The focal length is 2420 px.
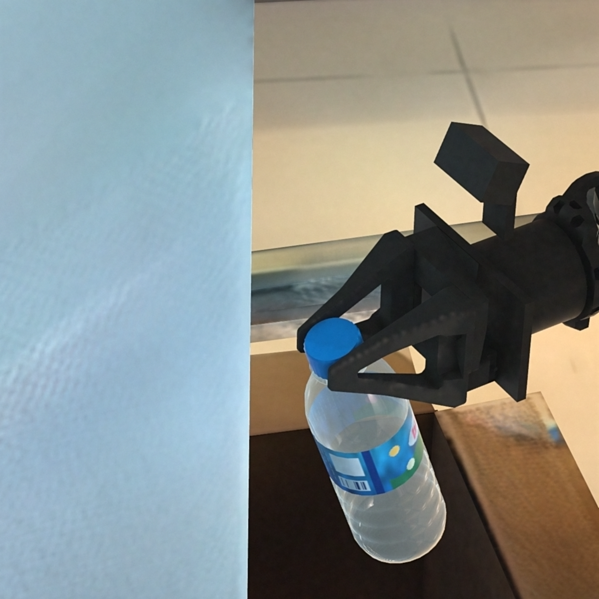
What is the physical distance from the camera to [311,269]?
1.607 m

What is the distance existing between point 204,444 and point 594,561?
0.544m

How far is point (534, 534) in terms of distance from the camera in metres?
1.416

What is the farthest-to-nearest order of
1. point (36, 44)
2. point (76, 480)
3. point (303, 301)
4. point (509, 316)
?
point (303, 301) → point (509, 316) → point (76, 480) → point (36, 44)

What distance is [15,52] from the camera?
2.504 feet

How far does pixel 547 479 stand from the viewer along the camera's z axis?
1.453 m

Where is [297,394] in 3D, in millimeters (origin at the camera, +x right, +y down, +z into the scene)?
(-1, 60, 1522)

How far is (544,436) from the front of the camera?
1.484m

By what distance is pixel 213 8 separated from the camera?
2.601 ft

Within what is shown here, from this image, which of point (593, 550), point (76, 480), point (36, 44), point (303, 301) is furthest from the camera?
point (303, 301)

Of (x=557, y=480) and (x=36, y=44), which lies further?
(x=557, y=480)

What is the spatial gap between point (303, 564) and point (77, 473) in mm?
698

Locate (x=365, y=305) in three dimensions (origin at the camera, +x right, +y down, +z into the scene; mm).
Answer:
(44, 4, 1613)

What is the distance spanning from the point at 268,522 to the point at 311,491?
0.113ft

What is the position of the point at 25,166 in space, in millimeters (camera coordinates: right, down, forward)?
(-90, -43, 789)

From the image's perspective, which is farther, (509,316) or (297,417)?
(297,417)

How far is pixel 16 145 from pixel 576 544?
70.0 centimetres

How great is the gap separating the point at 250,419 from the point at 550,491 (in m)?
0.194

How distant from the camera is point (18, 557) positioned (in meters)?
0.883

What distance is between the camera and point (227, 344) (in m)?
0.878

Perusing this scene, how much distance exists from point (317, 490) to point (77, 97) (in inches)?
30.27

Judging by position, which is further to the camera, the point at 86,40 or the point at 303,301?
the point at 303,301

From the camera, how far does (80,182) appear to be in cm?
80.4
